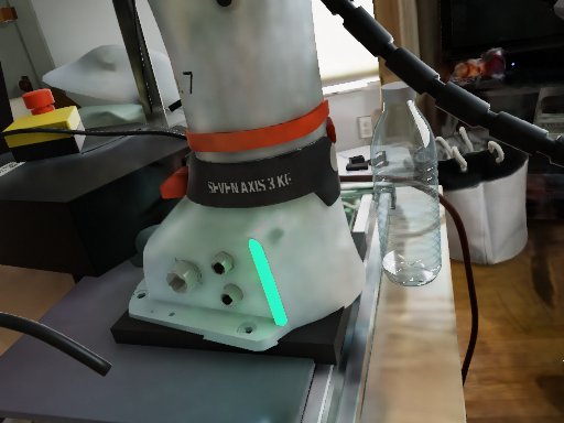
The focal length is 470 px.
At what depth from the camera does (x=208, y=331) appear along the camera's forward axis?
384 mm

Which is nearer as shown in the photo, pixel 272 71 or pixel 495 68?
pixel 272 71

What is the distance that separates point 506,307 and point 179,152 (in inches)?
51.28

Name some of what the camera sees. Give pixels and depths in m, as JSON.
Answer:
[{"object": "clear plastic bottle", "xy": [396, 177], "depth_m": 0.423}]

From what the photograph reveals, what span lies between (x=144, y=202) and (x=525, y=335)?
4.137 feet

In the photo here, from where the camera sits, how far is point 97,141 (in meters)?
0.674

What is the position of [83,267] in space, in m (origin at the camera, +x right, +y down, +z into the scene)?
(-0.212, 0.059, 0.504)

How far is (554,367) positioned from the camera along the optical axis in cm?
125.4

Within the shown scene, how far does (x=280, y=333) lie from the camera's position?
14.49 inches

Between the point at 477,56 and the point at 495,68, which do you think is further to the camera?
the point at 477,56

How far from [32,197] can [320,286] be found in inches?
12.77

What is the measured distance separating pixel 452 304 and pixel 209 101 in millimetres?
293

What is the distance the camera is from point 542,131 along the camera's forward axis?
6.58 inches

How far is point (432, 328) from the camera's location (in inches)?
16.62

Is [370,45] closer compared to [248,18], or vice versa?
[370,45]

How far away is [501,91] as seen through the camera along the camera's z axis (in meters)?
1.907

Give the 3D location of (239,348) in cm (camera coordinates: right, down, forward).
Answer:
(-3.4, 11.1, 38.3)

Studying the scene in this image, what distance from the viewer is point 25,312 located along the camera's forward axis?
572mm
